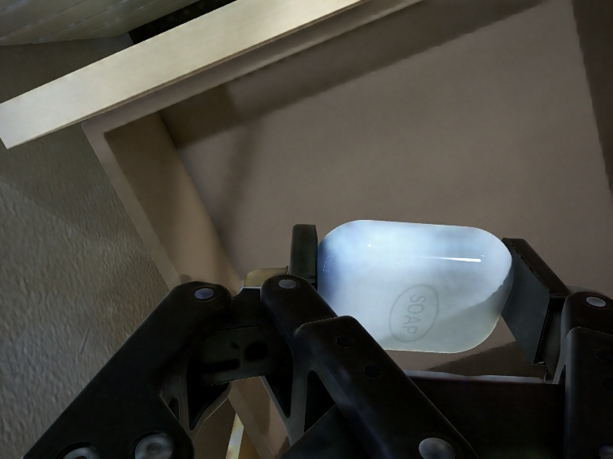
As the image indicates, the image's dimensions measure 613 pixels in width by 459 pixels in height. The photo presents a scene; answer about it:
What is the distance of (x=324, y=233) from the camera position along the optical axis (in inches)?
14.42

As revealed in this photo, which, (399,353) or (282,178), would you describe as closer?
(282,178)

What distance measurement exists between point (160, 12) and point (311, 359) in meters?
0.63

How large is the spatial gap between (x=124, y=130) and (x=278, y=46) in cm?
9.7

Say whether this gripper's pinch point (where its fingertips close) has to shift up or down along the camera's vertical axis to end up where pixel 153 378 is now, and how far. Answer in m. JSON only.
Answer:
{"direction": "down", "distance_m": 0.018}

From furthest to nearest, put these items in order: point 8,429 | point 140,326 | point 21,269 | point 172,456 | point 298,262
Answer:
point 21,269, point 8,429, point 298,262, point 140,326, point 172,456

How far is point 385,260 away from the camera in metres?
0.14

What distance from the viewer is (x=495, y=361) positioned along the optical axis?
401 mm

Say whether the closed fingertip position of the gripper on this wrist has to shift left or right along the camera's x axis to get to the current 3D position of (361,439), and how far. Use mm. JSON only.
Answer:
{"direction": "left", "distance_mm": 23}

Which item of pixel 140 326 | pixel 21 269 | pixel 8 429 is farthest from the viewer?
pixel 21 269

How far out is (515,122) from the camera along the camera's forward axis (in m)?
0.34

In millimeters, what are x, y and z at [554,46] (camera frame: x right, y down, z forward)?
(150, -111, 321)

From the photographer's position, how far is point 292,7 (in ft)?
0.70

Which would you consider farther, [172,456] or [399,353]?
[399,353]

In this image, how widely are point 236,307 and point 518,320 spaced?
8.0cm

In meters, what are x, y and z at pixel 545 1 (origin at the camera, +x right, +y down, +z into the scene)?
(0.141, -0.135, 0.312)

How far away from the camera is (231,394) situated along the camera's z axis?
0.30 metres

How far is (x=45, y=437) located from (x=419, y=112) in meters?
0.30

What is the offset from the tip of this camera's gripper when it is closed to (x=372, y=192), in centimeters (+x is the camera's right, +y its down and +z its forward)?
(1.3, -3.2, 18.3)

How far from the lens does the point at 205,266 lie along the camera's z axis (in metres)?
0.32

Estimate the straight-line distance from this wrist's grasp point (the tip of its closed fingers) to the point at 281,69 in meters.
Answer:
0.19

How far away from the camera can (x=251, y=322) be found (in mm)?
117

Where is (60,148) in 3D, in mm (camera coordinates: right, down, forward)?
(-220, -72, 473)

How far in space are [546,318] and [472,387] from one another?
0.160 ft

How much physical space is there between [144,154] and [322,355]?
0.23 m

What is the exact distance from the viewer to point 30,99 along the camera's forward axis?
22.8cm

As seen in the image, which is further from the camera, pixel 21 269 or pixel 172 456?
pixel 21 269
